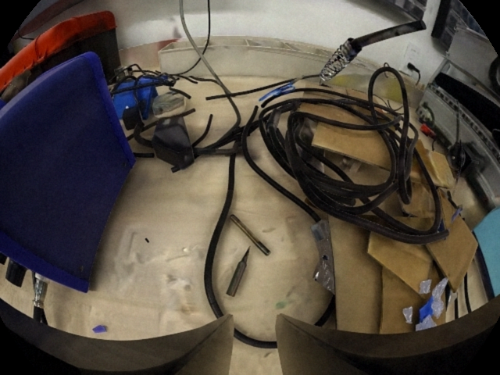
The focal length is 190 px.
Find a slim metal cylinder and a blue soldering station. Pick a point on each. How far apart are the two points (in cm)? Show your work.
Slim metal cylinder: at (248, 233), depth ~ 15.5 cm
Blue soldering station: at (58, 144), depth ~ 8.2 cm
Gap across the image ~ 14.4 cm
Depth gap = 15.5 - 8.2 = 7.3 cm
Straight-line distance = sqrt(gap across the image**2 + depth gap**2) = sqrt(14.4**2 + 7.3**2) = 16.1 cm
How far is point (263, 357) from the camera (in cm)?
9.9
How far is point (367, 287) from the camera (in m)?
0.106
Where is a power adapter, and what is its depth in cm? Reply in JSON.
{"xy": [177, 139], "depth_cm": 19.0}
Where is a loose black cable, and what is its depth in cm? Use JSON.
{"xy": [223, 216], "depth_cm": 15.8}
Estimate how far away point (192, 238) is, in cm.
15.4
